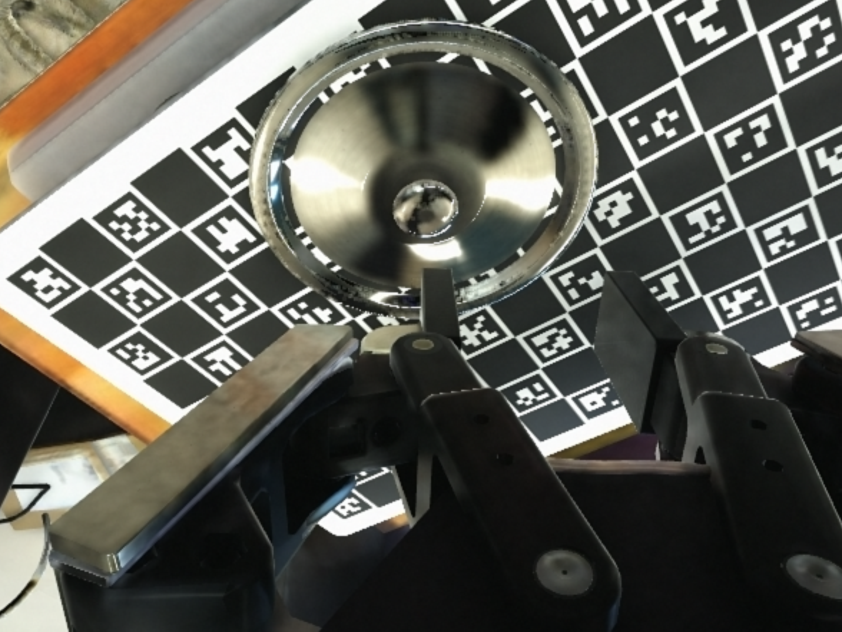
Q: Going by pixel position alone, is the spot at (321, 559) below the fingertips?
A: Yes.
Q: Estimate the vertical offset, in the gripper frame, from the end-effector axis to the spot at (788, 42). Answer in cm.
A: The up/down offset of the spot at (788, 42) from the tool axis, in the end effector's frame, is 5.7 centimetres up.
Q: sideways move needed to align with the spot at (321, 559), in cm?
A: About 6.7 centimetres left.
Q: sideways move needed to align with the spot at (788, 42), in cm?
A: About 6.8 centimetres right.
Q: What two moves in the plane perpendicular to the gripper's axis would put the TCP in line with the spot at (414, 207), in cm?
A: It's 2.6 centimetres left and 1.5 centimetres up in the gripper's frame.
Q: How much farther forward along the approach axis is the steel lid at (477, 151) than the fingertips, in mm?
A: Roughly 36 millimetres.
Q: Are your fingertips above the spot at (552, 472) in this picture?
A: Yes.
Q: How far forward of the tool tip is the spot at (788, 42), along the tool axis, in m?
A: I'd say 0.033 metres.
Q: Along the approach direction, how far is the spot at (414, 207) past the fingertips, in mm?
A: I'd say 28 millimetres.
